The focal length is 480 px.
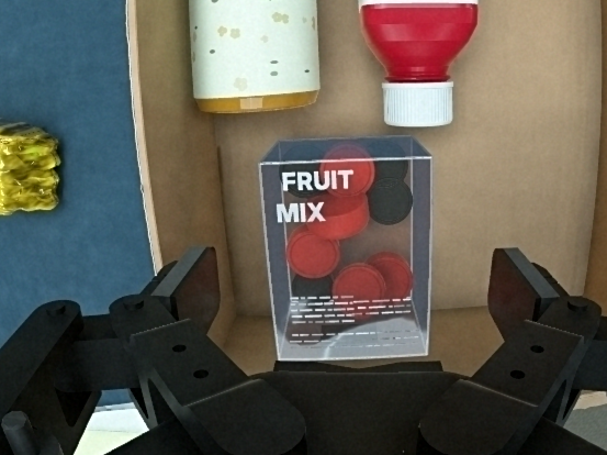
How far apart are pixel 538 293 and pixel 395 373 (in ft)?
0.156

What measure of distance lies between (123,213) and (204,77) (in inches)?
5.49

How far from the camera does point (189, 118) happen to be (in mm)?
243

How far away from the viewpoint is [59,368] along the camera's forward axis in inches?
3.94

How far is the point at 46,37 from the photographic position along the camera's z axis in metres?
0.285

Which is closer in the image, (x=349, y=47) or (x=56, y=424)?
(x=56, y=424)

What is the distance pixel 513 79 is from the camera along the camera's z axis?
0.876 feet

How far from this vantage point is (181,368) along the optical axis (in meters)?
0.075

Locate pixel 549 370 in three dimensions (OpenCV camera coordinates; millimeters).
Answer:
(39, 24, 69)

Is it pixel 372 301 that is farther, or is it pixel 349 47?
pixel 349 47

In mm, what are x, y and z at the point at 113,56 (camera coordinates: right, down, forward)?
(-126, -108, 286)

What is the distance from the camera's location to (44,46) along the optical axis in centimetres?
28.7

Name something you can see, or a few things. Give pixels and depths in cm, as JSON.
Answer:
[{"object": "transparent box", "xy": [368, 306], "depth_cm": 24.3}, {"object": "yellow snack packet", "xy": [15, 159], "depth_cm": 28.1}]

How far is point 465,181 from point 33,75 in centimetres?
30.4

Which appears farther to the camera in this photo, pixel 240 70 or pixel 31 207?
pixel 31 207

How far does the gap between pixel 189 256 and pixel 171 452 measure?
7.7cm

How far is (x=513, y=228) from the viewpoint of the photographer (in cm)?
29.8

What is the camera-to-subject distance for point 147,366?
79 millimetres
